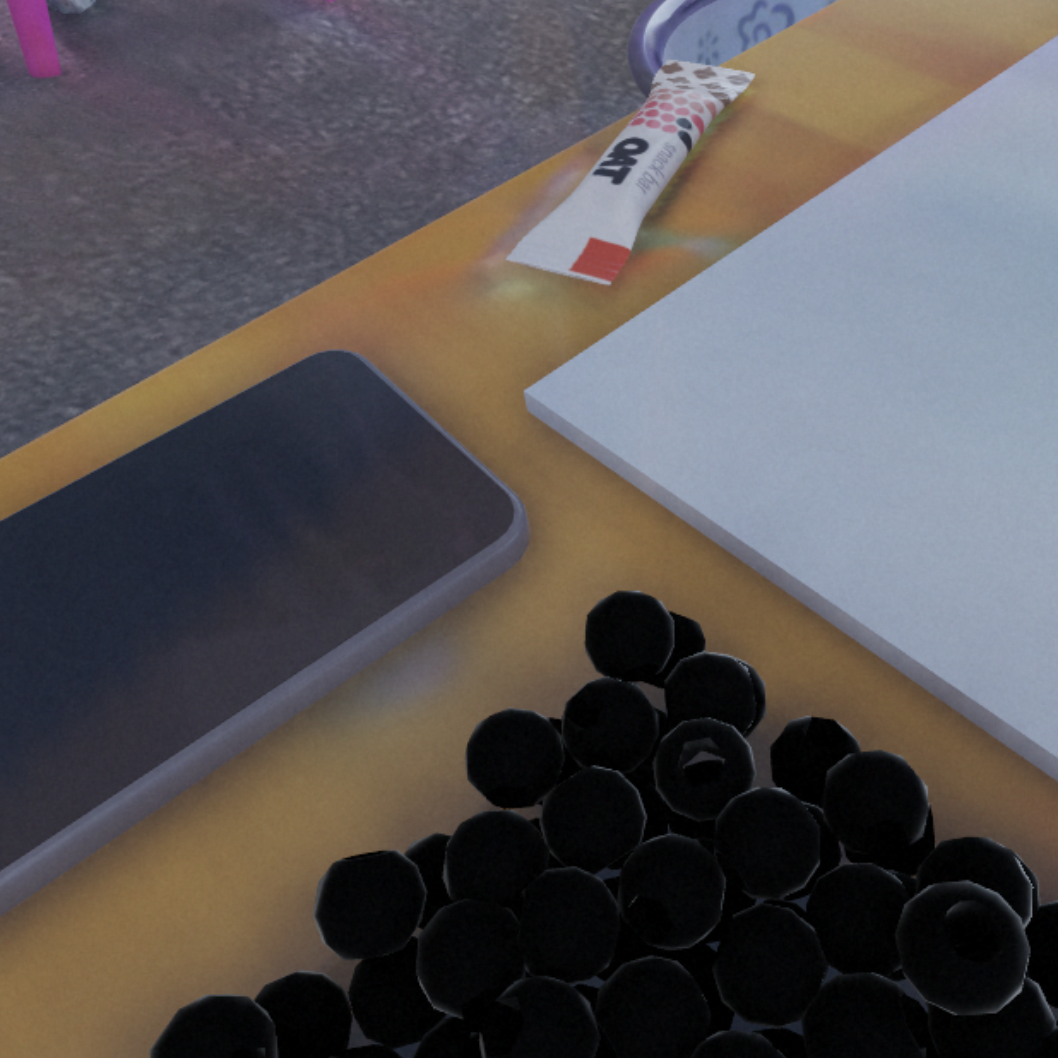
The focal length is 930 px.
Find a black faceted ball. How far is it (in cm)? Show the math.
Position in the image: (952, 986)
Edge pixels: (899, 953), (1028, 942)
Size in the image = √((1028 - 899)² + (953 - 942)²) = 129 px
Physical size ≈ 1.4 cm
Distance = focal length · physical size / size in the image = 930 · 1.4 / 129 = 10.1 cm
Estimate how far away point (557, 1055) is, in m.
0.105
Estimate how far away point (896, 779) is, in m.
0.121
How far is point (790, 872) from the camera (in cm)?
11.7
